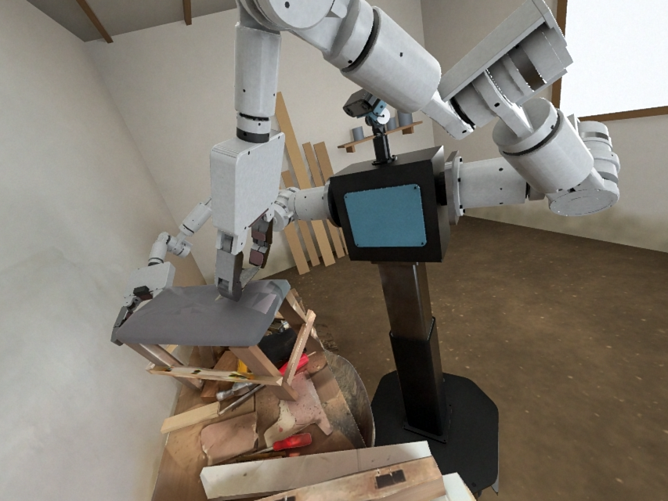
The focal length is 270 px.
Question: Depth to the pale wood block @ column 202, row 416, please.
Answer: 26 in

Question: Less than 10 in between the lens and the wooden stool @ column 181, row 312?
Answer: no

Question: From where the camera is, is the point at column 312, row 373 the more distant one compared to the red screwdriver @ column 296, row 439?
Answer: yes

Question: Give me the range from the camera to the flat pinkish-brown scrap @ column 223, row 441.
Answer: 23 in

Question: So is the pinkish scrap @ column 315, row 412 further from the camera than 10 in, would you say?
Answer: yes

